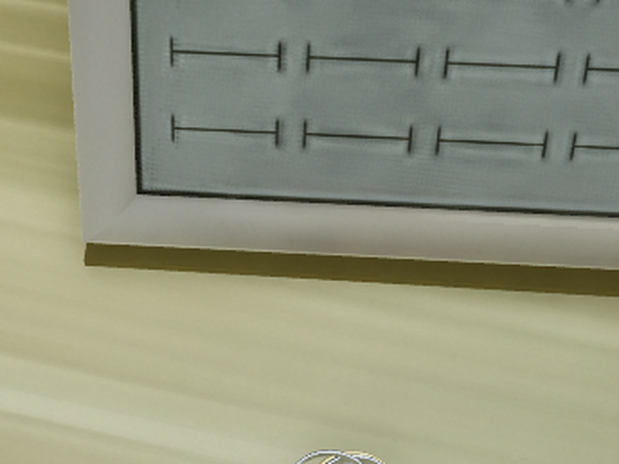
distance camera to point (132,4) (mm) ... 262
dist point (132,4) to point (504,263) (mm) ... 108
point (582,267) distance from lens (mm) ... 290
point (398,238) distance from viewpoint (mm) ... 283
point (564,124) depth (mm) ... 273
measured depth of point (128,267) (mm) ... 295
